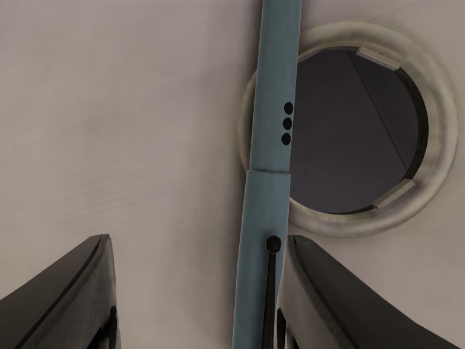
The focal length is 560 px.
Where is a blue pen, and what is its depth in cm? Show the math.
Position in the image: (269, 119)
Opposite edges: (256, 83), (295, 86)
Span in the image = sqrt((295 - 256)**2 + (86 - 83)**2) = 39 px
Actual span ~ 1.2 cm
Depth = focal length * actual span / span in the image = 560 * 1.2 / 39 = 17.2 cm
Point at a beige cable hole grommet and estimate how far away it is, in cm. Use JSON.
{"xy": [437, 162], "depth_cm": 17.6}
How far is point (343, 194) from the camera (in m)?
0.922
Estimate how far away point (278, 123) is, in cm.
16.6
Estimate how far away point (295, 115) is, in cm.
92.0
